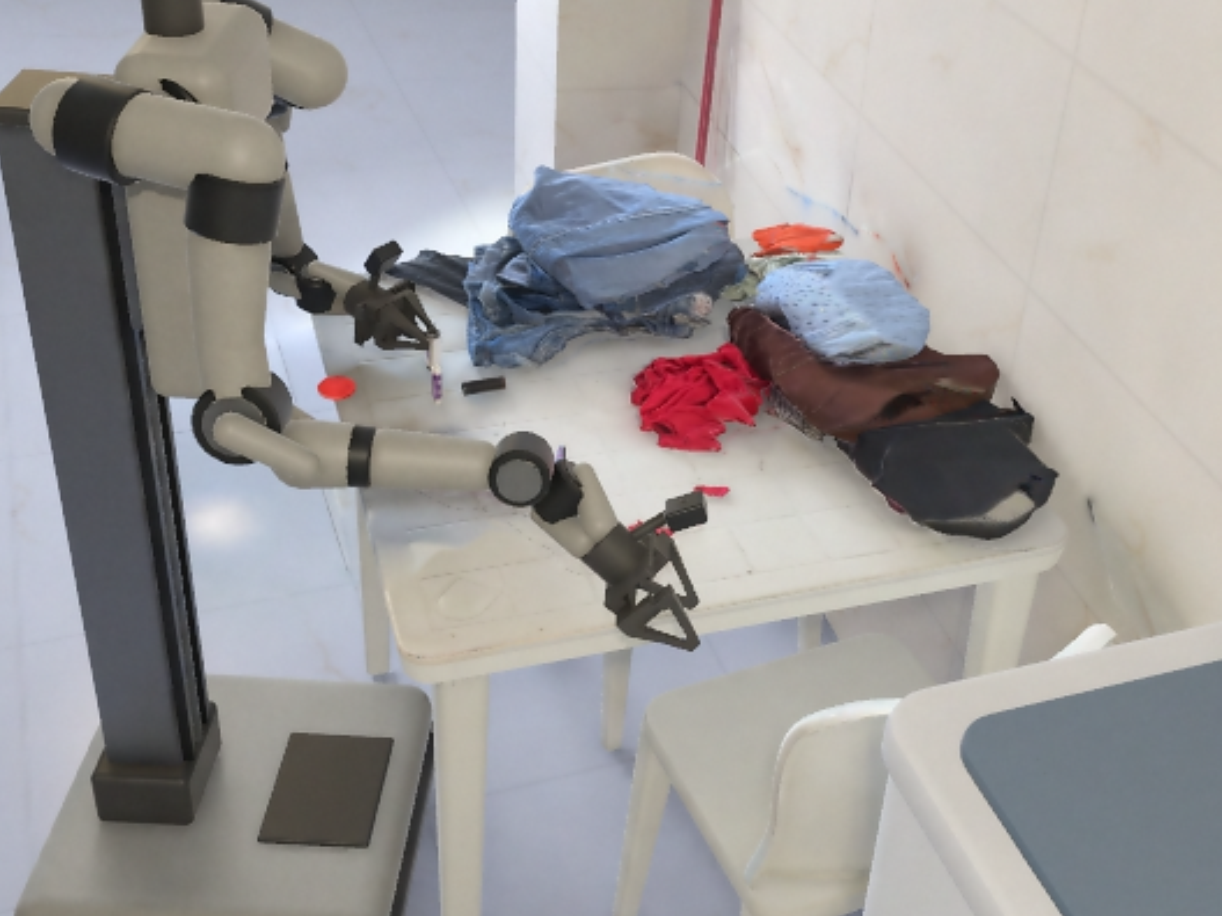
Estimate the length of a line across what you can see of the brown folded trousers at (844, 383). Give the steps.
Real span ≈ 31.4 cm
Edges: (739, 361), (963, 408)
Span in pixels = √((963 − 739)² + (408 − 361)²) = 229 px
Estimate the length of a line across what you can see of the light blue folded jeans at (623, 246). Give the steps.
Real span ≈ 30.1 cm
Edges: (508, 226), (711, 262)
Span in pixels = √((711 − 508)² + (262 − 226)²) = 206 px
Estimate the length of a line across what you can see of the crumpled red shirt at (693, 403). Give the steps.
Real span ≈ 17.5 cm
Edges: (640, 414), (762, 389)
Span in pixels = √((762 − 640)² + (414 − 389)²) = 125 px
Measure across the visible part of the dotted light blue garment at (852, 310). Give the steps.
Real span ≈ 23.8 cm
Edges: (755, 310), (929, 310)
Span in pixels = 929 − 755 = 174 px
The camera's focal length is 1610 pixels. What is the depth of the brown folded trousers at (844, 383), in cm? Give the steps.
Depth = focal length × real span ÷ span in pixels = 1610 × 31.4 ÷ 229 = 220.8 cm
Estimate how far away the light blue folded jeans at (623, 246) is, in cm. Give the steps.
Depth = focal length × real span ÷ span in pixels = 1610 × 30.1 ÷ 206 = 235.2 cm
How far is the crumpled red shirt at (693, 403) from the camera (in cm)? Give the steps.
Depth = focal length × real span ÷ span in pixels = 1610 × 17.5 ÷ 125 = 225.4 cm
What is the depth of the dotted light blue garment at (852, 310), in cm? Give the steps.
Depth = focal length × real span ÷ span in pixels = 1610 × 23.8 ÷ 174 = 220.2 cm
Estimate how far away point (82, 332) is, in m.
1.790
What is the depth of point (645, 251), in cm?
229.4
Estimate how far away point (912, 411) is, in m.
2.093
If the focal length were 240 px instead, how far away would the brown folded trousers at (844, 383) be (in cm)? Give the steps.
Depth = focal length × real span ÷ span in pixels = 240 × 31.4 ÷ 229 = 32.9 cm
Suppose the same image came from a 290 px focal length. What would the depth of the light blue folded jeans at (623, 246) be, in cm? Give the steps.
Depth = focal length × real span ÷ span in pixels = 290 × 30.1 ÷ 206 = 42.4 cm
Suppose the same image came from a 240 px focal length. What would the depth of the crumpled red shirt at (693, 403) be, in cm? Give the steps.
Depth = focal length × real span ÷ span in pixels = 240 × 17.5 ÷ 125 = 33.6 cm
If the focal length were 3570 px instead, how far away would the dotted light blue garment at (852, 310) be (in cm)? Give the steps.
Depth = focal length × real span ÷ span in pixels = 3570 × 23.8 ÷ 174 = 488.3 cm
